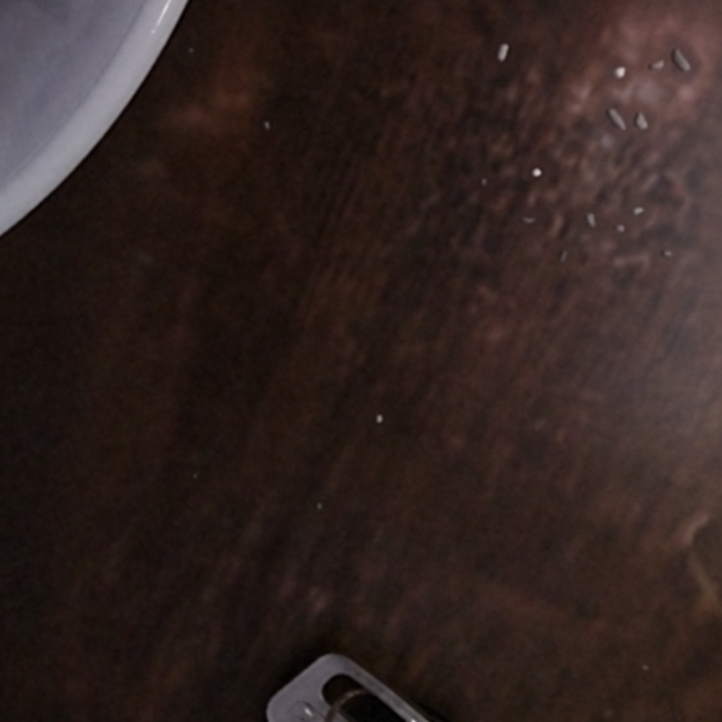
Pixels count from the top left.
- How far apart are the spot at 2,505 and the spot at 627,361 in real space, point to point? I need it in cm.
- Approximately 9.4 cm.
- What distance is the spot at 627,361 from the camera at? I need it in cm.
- Approximately 13.3 cm.
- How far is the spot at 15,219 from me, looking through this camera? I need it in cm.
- Approximately 7.5 cm.
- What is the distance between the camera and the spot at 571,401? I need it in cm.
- Approximately 13.5 cm.
